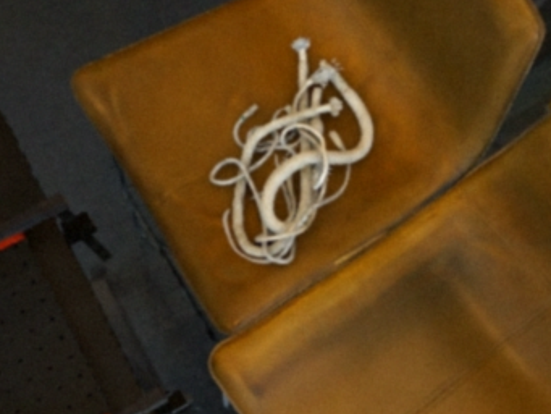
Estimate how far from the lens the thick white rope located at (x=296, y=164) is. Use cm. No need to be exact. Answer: It's 99 centimeters away.
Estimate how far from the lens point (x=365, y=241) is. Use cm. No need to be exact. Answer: It's 98 centimeters away.
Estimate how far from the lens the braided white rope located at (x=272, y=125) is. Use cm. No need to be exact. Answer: It's 103 centimeters away.
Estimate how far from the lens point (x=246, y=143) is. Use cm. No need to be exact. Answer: It's 104 centimeters away.
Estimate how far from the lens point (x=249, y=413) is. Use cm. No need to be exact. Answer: It's 93 centimeters away.
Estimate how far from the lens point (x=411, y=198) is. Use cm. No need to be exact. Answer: It's 100 centimeters away.
